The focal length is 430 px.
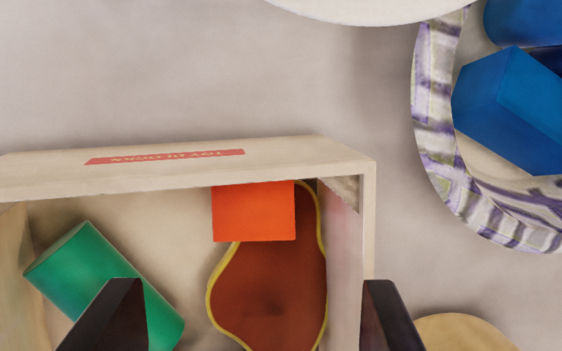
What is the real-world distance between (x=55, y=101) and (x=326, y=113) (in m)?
0.112

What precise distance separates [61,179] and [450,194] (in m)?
0.139

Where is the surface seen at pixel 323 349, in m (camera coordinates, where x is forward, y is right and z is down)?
(0.203, 0.020, 0.083)

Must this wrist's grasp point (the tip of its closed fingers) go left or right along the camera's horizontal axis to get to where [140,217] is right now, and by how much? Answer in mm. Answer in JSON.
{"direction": "left", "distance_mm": 53}

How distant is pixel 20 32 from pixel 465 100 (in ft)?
0.589

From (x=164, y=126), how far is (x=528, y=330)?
0.227m

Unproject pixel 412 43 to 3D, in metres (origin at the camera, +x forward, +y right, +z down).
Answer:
(0.191, 0.059, -0.059)

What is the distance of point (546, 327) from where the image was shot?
244 mm

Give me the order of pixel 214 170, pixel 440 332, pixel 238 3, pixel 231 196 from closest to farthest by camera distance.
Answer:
pixel 214 170, pixel 231 196, pixel 238 3, pixel 440 332

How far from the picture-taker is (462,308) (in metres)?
0.230

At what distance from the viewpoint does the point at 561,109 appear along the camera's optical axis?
0.176m

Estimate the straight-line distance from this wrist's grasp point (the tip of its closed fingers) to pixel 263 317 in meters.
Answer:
0.092

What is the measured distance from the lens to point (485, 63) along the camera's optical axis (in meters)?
0.181

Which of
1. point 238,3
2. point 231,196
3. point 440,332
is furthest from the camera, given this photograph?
point 440,332

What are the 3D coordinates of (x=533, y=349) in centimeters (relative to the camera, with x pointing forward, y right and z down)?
(24.6, 14.5, 10.0)

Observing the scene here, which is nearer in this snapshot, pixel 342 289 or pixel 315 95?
pixel 342 289

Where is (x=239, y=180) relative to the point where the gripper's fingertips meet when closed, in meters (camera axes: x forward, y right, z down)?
(0.026, -0.006, -0.029)

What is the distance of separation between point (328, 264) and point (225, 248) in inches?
1.83

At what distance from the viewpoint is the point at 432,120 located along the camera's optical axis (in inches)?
6.29

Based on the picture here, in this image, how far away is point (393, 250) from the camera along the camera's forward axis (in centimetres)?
21.4

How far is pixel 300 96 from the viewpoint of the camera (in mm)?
187

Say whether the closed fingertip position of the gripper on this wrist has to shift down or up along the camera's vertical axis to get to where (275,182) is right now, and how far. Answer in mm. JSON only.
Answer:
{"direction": "up", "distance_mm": 28}

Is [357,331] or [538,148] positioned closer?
[357,331]

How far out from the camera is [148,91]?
0.175 meters

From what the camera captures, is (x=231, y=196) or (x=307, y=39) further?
(x=307, y=39)

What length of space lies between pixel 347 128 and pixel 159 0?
95 mm

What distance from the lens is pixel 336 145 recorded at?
0.530 ft
